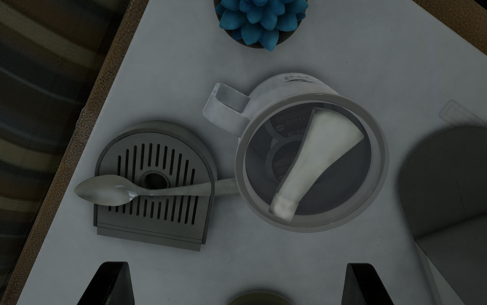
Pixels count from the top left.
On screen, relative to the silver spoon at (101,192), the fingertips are lower.
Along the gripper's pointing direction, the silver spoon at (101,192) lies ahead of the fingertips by 0.162 meters.
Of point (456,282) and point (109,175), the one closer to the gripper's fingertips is point (109,175).
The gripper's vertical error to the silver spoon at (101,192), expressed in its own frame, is 0.063 meters down.
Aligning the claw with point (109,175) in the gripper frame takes 0.113 meters left and 0.044 meters down.
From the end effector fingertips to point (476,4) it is 0.327 meters.
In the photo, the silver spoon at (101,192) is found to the left of the gripper.
